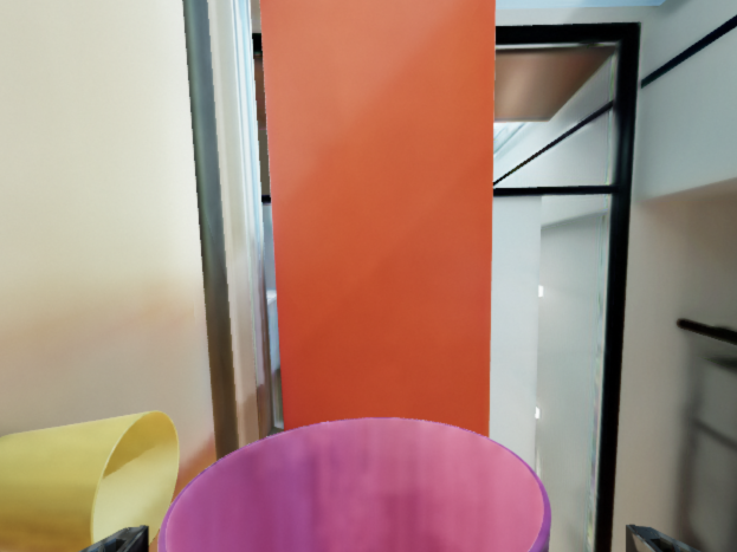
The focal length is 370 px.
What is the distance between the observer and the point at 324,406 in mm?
530

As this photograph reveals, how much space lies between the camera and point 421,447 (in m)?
0.109

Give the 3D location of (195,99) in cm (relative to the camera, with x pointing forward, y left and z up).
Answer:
(44.8, 21.1, 21.6)

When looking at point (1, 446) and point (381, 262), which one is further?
point (381, 262)

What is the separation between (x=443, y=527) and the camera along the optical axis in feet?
0.334

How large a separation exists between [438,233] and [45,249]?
40.6 cm

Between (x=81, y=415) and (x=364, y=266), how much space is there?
33.6 cm

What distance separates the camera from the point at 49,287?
0.775ft

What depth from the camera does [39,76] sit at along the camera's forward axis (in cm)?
23.3

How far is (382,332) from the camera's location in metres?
0.516

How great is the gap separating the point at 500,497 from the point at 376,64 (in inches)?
20.02

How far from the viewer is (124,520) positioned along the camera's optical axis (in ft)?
0.705

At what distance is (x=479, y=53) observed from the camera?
0.475m

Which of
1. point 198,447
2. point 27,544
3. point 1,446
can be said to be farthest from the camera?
point 198,447

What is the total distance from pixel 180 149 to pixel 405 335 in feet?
1.186

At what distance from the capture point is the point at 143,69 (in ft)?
1.121

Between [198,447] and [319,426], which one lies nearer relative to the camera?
[319,426]

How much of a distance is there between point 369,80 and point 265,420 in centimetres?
49.4

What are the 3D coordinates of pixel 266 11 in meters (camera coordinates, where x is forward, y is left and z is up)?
(0.468, 0.130, 0.339)

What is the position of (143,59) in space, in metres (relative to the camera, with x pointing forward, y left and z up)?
(0.342, 0.210, 0.202)

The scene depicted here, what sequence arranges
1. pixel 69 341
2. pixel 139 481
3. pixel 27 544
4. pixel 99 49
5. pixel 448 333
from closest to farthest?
pixel 27 544 → pixel 139 481 → pixel 69 341 → pixel 99 49 → pixel 448 333

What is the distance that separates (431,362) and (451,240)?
0.575 feet

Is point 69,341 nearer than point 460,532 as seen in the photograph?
No
